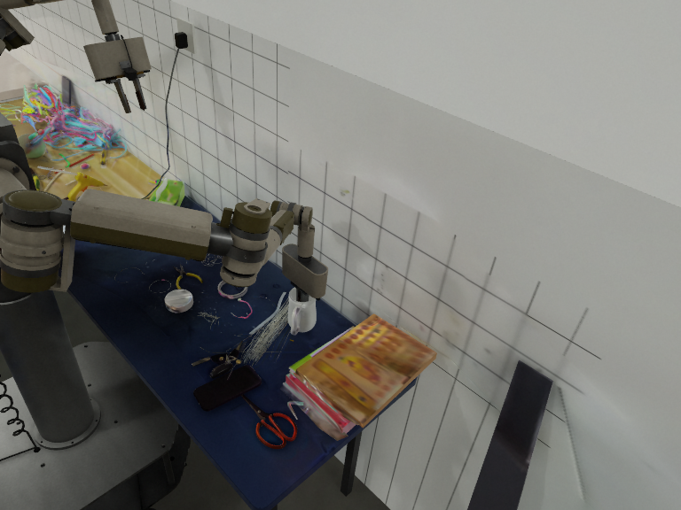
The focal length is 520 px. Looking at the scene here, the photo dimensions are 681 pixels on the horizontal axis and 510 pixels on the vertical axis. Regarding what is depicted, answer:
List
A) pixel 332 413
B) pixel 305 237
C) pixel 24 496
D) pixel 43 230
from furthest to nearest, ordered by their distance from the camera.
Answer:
pixel 24 496, pixel 305 237, pixel 332 413, pixel 43 230

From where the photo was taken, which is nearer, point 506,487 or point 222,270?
point 222,270

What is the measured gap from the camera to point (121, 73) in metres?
1.360

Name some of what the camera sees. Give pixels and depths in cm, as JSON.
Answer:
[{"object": "dark slat", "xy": [505, 492], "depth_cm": 125.7}, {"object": "red handled scissors", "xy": [262, 416], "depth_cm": 126.1}, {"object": "white mug", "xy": [301, 318], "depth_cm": 145.0}, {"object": "black phone", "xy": [230, 389], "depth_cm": 130.4}, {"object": "yellow hot glue gun", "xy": [82, 183], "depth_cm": 192.3}]

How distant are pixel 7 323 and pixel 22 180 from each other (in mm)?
439

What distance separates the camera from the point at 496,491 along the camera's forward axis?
4.184ft

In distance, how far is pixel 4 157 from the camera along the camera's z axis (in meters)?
0.962

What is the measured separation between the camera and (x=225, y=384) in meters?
1.314

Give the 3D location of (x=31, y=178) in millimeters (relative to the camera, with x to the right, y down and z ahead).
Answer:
(-601, -149, 1015)

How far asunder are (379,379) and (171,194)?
1092 millimetres

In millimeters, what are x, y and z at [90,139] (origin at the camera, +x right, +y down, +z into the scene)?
(-1090, -505, 2279)

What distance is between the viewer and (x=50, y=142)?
87.52 inches

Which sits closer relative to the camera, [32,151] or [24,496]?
[24,496]

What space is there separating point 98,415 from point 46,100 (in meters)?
1.630

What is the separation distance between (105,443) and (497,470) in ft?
3.720

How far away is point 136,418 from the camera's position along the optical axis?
5.415 feet

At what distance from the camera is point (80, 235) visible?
0.837 m

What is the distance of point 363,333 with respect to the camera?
1355 mm
